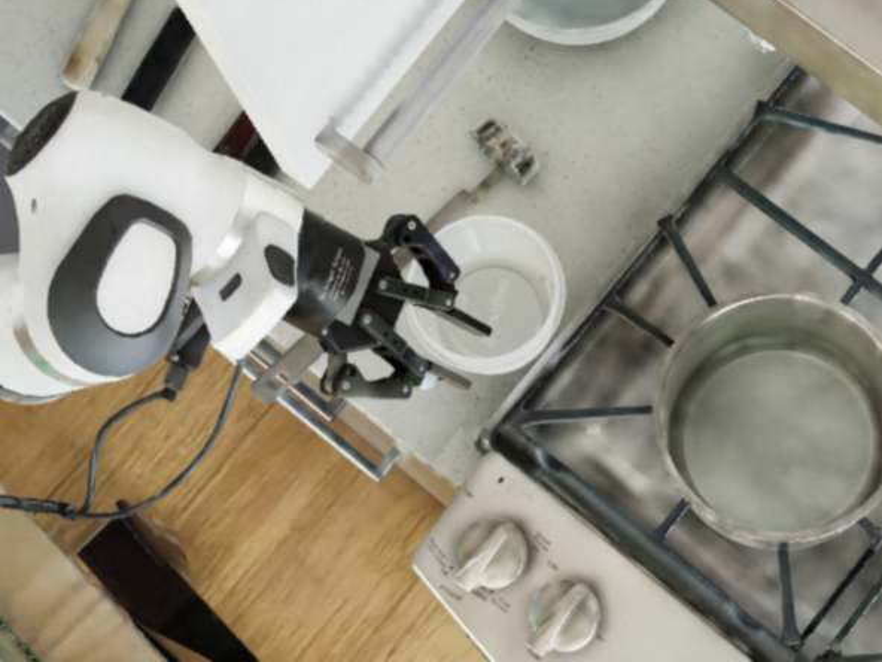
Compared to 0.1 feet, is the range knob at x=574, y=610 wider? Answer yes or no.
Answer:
yes
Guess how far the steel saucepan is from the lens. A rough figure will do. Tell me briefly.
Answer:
I'd estimate 5 feet.
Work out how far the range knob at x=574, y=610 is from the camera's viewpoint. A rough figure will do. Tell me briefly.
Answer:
Somewhere near 5 feet.
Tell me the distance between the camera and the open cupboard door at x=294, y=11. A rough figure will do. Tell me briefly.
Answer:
Depth: 3 feet.
